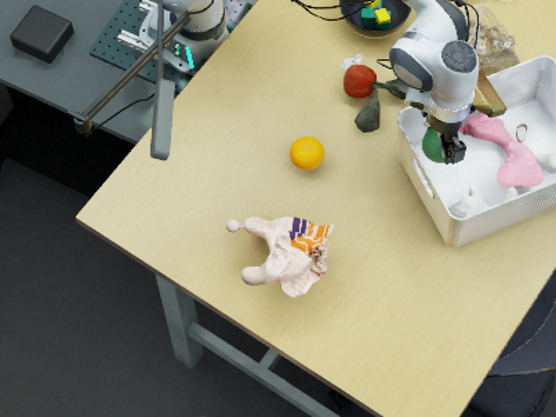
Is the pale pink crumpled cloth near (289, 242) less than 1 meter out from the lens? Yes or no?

no

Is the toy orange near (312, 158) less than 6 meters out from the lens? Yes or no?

yes

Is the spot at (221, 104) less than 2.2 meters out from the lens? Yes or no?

no

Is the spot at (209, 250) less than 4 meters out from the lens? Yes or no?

yes

